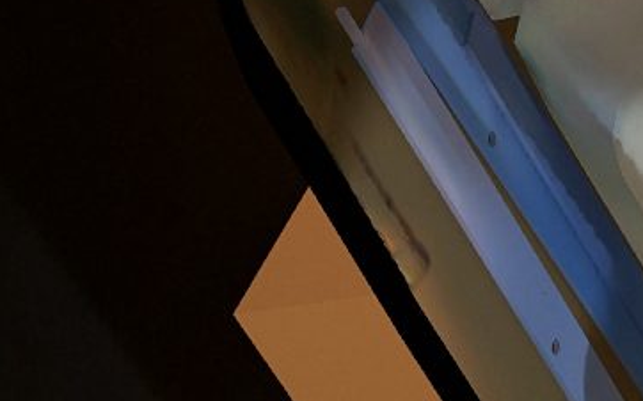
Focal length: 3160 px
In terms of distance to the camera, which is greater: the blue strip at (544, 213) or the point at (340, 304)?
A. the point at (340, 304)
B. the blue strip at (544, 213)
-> A
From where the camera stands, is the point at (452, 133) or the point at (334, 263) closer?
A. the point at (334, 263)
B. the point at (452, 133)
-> B
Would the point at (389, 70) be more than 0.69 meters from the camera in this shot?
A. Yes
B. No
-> A
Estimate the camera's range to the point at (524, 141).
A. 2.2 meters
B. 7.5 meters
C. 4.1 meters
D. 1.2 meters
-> D
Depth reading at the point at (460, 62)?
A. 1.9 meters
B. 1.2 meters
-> B
